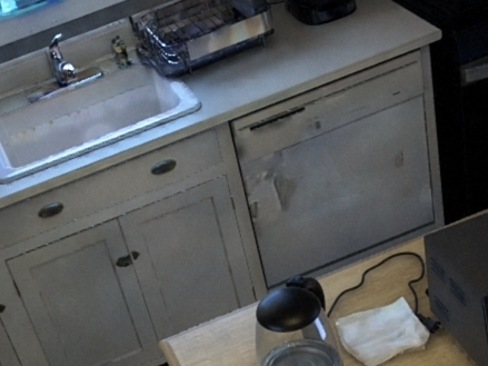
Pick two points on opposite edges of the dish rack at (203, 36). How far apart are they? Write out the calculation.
True size ≈ 45.5 cm
Endpoints: (140, 51), (266, 1)
Size in the image = √((266 - 140)² + (51 - 1)²) = 136 px
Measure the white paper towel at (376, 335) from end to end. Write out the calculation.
True size ≈ 15.7 cm
Endpoints: (343, 346), (420, 321)
Size in the image = √((420 - 343)² + (346 - 321)²) = 81 px
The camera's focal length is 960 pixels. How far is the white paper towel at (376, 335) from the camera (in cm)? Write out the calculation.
Depth = focal length · true size / size in the image = 960 · 15.7 / 81 = 186.1 cm
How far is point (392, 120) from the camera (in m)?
2.971
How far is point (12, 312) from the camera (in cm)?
295.0
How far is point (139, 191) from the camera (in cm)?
285.4
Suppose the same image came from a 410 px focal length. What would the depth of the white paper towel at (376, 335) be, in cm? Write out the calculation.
Depth = focal length · true size / size in the image = 410 · 15.7 / 81 = 79.5 cm
